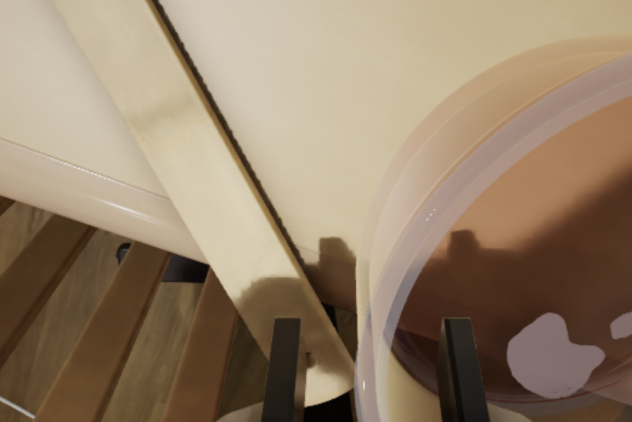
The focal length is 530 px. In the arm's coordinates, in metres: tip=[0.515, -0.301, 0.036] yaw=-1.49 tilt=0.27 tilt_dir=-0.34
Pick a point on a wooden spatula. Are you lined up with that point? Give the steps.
Wooden spatula: at (196, 148)
Going straight down, the gripper lands at: (357, 272)
Gap right in the picture: about -0.046 m
Gap up in the picture: about 0.043 m
Picture right, in the arm's axes = (cos(yaw), sin(yaw)) = (cos(-1.49), sin(-1.49)) = (0.081, -0.997)
Picture up, in the arm's axes = (-sin(yaw), cos(yaw)) = (0.997, 0.081)
Move = gap right * picture right + gap up * picture up = -0.046 * (0.081, -0.997) + 0.043 * (0.997, 0.081) = (0.039, 0.049) m
Goal = tip + move = (0.515, -0.301) + (0.039, 0.049) = (0.554, -0.252) m
Distance to move = sqrt(0.039^2 + 0.049^2) = 0.063 m
Lined up (within 0.02 m)? 0.063 >= 0.02, so no
